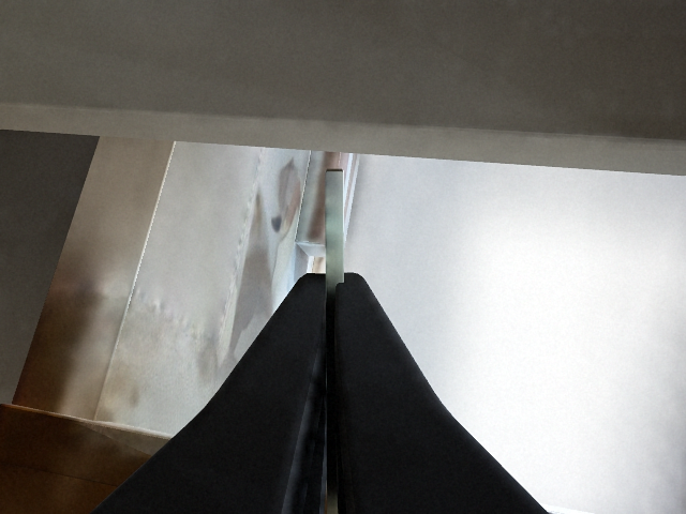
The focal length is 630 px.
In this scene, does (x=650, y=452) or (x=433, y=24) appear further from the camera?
(x=650, y=452)

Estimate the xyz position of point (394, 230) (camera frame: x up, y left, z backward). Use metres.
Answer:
(0.024, -0.047, -0.573)

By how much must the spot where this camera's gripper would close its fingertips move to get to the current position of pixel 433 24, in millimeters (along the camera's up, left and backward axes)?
(81, -30, -116)

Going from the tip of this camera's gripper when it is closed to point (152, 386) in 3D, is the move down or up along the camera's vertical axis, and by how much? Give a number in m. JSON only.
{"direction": "down", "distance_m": 0.051}

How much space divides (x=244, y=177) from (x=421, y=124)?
0.631ft

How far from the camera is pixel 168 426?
0.302 m

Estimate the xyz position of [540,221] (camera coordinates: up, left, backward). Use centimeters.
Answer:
(3.1, -17.3, -55.3)

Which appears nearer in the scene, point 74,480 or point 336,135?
point 336,135

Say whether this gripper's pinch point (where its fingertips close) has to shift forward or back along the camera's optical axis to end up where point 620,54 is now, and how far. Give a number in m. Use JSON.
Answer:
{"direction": "forward", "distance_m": 0.101}

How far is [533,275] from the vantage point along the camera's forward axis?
0.538 m

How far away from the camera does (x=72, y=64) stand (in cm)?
22.0

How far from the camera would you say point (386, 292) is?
1.819 feet

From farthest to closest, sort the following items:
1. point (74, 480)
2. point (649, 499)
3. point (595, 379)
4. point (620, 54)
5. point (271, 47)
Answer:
point (595, 379) → point (649, 499) → point (74, 480) → point (271, 47) → point (620, 54)

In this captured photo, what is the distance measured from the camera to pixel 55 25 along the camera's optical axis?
0.228 metres

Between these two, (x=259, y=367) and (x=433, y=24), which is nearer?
(x=259, y=367)

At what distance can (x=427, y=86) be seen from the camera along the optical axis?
192mm

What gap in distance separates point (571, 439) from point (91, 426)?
1.242 feet

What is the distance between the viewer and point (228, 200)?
1.129ft

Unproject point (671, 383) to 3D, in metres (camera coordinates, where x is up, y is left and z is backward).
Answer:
(-0.098, -0.254, -0.490)

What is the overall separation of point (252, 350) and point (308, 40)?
0.169m

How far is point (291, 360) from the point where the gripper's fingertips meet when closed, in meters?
0.029

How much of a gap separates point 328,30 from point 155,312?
0.144m

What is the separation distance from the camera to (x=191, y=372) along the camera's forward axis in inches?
12.60

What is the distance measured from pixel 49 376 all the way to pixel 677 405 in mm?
444

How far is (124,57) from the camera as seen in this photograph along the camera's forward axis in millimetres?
217

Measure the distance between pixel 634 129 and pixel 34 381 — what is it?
0.762ft

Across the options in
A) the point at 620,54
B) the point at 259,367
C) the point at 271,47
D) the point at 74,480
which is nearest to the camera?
the point at 259,367
